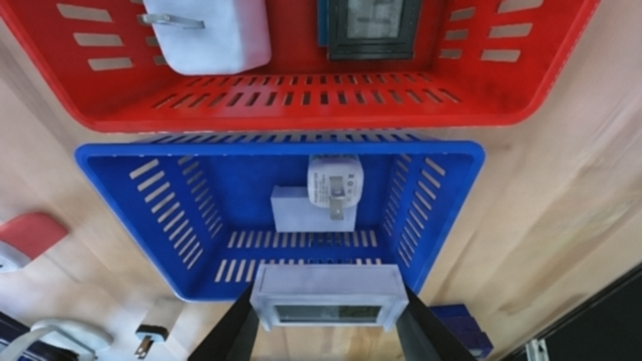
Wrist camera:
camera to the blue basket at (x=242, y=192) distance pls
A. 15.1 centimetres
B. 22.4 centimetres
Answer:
A
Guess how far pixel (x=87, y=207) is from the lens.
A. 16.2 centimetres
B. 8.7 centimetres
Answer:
A
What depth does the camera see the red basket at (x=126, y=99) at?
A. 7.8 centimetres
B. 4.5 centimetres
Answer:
A
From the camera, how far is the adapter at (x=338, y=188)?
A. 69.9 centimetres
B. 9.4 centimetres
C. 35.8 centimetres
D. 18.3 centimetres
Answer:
B
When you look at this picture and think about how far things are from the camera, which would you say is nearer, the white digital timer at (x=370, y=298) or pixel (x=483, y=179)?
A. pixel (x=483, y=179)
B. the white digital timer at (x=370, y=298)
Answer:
B
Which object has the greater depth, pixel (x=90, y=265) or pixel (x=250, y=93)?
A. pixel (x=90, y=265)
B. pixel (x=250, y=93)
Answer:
A
